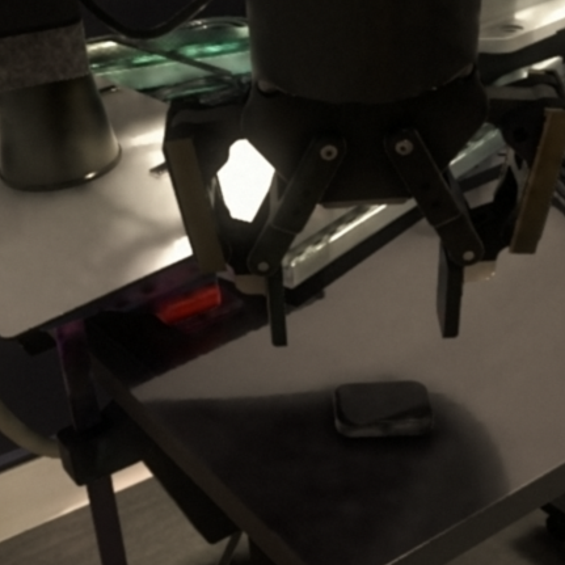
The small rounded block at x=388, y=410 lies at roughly 43.6cm from the camera.
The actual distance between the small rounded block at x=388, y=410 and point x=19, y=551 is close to 143.6cm.
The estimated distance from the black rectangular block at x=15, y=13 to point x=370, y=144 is 23.4cm.
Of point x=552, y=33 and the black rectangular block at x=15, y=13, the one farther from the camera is point x=552, y=33.
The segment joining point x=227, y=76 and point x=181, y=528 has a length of 118.5cm.
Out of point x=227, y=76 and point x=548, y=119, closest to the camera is point x=548, y=119.
